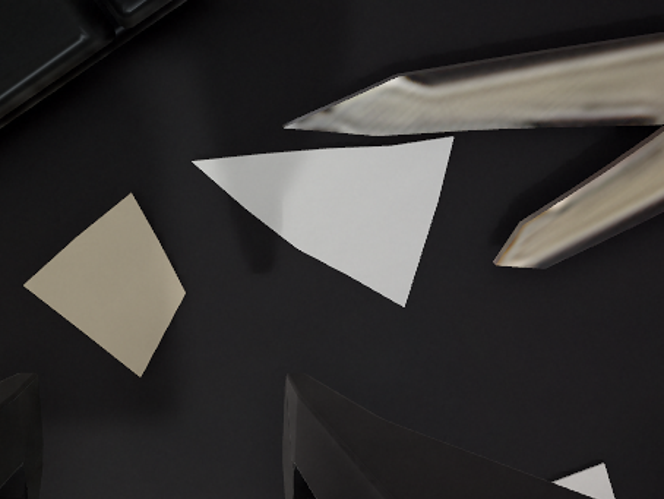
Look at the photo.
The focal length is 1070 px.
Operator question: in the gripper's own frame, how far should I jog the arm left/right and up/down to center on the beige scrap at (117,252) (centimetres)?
left by 0.7 cm; up by 1.6 cm
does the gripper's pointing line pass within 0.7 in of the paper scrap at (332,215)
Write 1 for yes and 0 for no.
0
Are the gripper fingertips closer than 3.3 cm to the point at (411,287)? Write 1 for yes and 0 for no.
0
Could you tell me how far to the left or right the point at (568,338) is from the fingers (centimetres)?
right by 6.4 cm
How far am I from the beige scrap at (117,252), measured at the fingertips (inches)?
1.1 in
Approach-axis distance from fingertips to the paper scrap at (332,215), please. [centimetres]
2.1 cm
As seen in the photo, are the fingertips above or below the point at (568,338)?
below
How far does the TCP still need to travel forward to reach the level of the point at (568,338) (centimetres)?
2.3 cm
